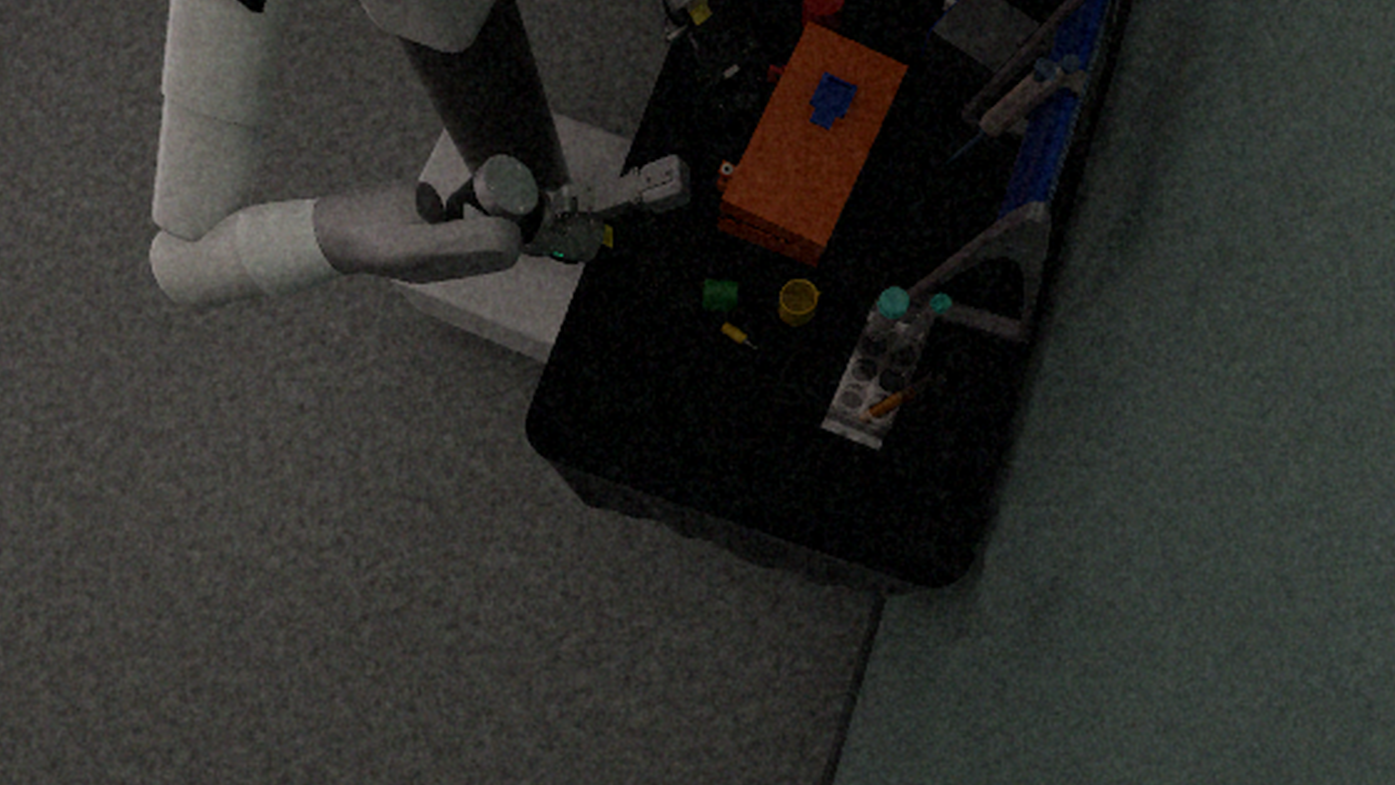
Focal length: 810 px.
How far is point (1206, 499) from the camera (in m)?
0.52
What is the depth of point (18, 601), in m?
1.89
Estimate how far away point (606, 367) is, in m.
1.08
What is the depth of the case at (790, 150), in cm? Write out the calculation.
Real span ≈ 28.9 cm
Opposite edges: (749, 241), (842, 37)
Apparent span = √((842 - 749)² + (241 - 37)²) = 224 px
Distance from the camera = focal length · real span / apparent span = 810 · 28.9 / 224 = 104.5 cm
